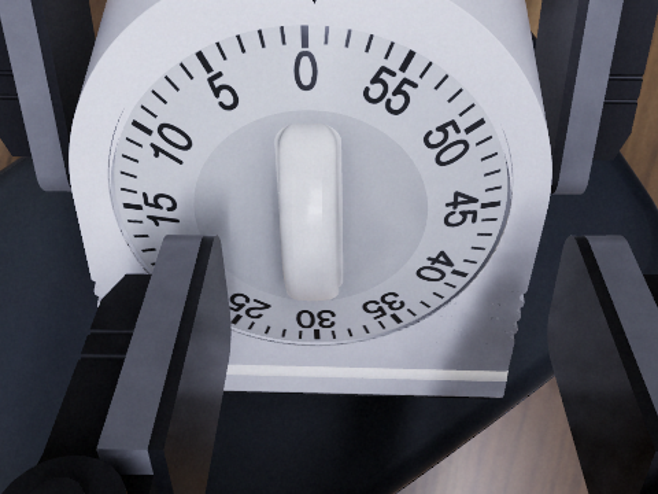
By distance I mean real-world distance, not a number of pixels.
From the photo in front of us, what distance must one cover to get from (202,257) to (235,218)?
2.6 cm

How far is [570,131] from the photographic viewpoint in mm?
129

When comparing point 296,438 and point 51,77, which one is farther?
point 296,438

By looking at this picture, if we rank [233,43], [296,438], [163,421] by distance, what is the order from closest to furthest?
[163,421], [233,43], [296,438]

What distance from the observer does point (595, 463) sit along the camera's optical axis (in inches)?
3.80

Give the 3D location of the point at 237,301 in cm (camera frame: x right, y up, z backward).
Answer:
(-1.6, -0.9, -14.1)

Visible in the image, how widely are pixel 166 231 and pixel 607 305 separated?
0.234ft

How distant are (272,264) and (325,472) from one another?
0.407 feet

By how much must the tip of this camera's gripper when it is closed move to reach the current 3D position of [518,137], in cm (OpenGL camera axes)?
(2.0, 2.5, -1.1)

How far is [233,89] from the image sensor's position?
0.12 m

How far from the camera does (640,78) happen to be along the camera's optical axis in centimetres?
12.8

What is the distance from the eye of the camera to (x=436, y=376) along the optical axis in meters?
0.16

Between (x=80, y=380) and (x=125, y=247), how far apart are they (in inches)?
1.89

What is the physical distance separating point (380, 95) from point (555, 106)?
0.03 m

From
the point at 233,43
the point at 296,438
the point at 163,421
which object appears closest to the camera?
the point at 163,421

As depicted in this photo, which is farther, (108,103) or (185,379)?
(108,103)

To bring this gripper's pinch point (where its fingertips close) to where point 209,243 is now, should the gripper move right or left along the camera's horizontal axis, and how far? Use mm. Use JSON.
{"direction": "left", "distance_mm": 24}

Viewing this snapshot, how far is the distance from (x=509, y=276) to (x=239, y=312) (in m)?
0.05

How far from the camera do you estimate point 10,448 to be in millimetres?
242

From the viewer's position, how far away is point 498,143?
12.3cm

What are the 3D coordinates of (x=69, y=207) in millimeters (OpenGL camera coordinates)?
(-81, 12, -252)

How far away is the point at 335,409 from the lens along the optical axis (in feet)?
0.79

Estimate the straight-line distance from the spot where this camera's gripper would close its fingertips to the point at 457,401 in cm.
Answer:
14.0

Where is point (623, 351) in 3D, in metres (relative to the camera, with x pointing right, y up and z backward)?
(0.033, -0.012, -0.088)

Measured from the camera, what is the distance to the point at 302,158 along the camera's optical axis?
0.379 ft

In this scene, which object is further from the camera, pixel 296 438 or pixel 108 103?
pixel 296 438

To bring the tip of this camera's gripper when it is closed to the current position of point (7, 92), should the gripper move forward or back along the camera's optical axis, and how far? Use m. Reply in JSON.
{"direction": "forward", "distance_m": 0.020}
